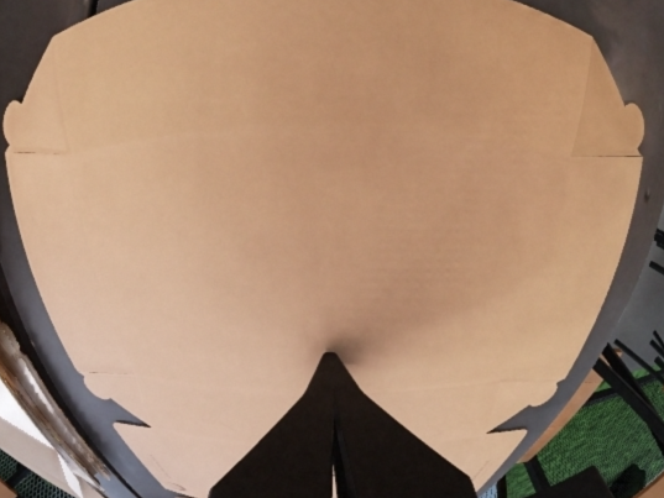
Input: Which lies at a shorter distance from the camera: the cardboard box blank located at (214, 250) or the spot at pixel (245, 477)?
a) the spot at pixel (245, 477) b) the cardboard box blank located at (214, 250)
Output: a
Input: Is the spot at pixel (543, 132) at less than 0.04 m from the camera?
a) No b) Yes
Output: a
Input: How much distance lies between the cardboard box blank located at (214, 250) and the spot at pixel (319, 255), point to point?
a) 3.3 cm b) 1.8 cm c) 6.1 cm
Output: a
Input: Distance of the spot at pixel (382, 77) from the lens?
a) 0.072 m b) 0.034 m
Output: a
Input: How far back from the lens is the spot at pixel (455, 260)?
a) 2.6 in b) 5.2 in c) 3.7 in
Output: c
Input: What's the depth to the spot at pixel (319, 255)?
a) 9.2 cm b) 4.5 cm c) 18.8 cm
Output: a
